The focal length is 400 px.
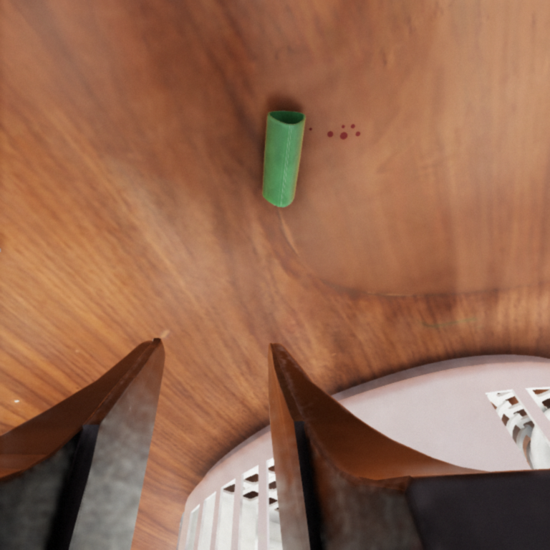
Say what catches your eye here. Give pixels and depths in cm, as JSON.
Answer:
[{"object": "green pen cap", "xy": [284, 140], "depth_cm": 13.0}]

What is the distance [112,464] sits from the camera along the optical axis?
91mm

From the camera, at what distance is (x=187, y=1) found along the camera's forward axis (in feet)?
0.373

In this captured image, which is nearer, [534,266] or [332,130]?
[332,130]

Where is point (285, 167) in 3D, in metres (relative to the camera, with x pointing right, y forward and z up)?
(0.003, 0.136, 0.036)

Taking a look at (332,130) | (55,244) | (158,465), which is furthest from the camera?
(158,465)

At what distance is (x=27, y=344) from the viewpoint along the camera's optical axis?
0.199 m

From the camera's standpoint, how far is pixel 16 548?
0.058m

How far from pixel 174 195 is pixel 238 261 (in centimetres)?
4.0

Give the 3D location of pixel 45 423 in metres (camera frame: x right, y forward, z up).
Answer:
(-0.046, 0.081, -0.030)

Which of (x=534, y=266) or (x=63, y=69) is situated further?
(x=534, y=266)

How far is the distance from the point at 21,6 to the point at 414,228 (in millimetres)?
154

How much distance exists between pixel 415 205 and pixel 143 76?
4.40 inches

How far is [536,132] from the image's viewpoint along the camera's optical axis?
0.150 m

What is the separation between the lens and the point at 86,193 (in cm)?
14.9

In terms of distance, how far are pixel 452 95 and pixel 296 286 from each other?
0.099 metres

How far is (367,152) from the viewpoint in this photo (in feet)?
0.488

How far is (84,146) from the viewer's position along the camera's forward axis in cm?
13.8
